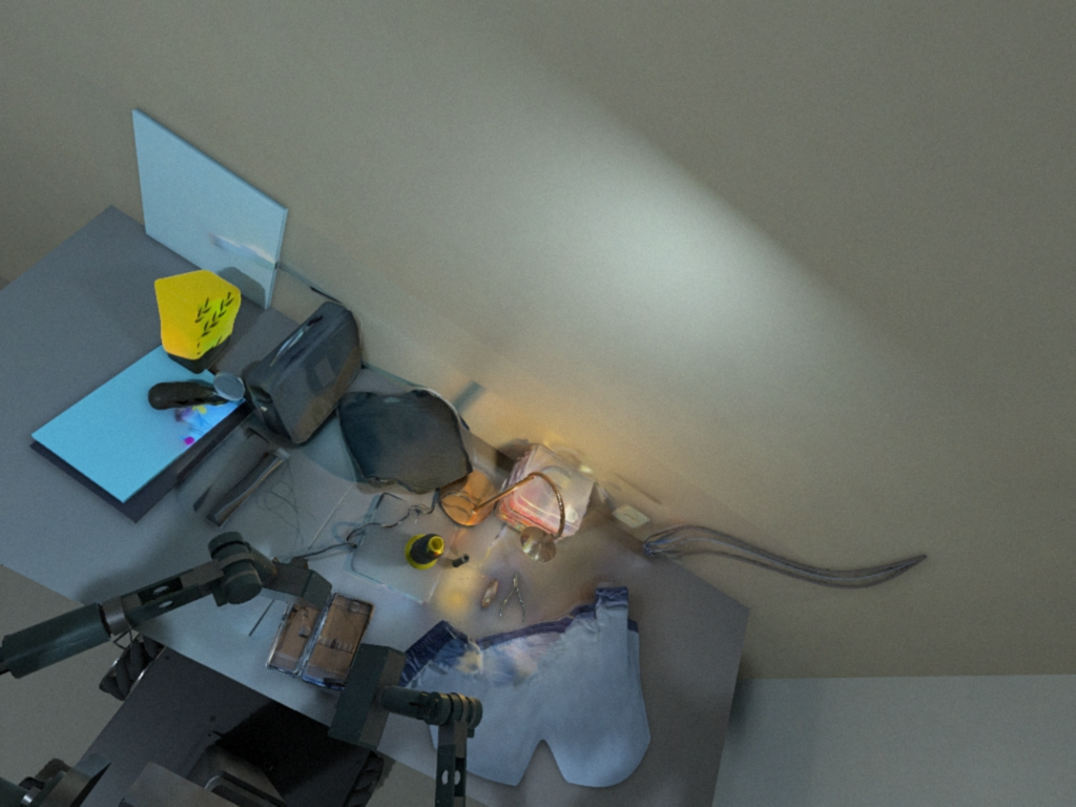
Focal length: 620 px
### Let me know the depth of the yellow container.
3.6 feet

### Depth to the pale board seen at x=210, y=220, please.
3.9 feet

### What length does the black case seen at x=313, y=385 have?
0.9 feet

